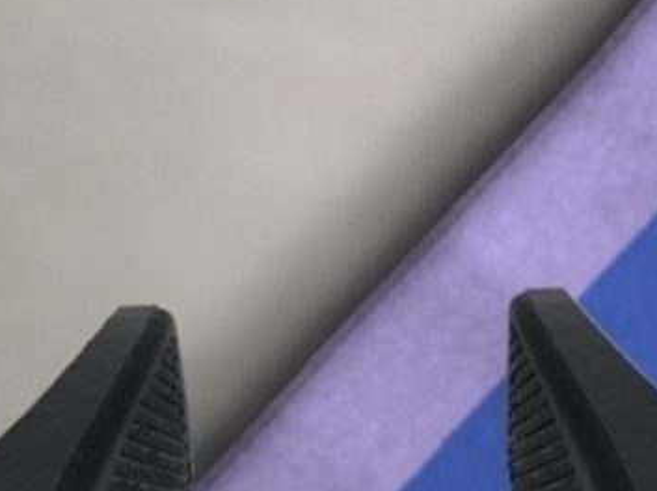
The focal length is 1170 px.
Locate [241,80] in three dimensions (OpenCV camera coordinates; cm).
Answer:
(-1.3, -2.5, 17.8)

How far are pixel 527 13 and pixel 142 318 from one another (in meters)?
0.097

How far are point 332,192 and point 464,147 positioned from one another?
24 mm

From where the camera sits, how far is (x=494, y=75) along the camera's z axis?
0.190 m

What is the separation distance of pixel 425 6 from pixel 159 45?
4.2cm

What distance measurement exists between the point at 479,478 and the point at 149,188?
0.249ft

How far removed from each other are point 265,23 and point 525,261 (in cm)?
5.7

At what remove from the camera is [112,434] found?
100mm

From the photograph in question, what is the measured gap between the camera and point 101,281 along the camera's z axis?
18.1cm

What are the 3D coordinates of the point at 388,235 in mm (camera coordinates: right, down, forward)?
(10, -2, 194)

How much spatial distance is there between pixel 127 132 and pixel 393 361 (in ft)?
0.184

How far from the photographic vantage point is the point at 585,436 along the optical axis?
94mm

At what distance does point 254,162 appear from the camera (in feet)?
0.600

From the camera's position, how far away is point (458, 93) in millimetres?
190

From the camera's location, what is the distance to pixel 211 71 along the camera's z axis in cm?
17.6

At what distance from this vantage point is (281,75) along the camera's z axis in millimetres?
180

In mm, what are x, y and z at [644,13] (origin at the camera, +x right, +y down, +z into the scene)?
(51, -37, 186)

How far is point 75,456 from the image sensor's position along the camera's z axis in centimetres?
9.5
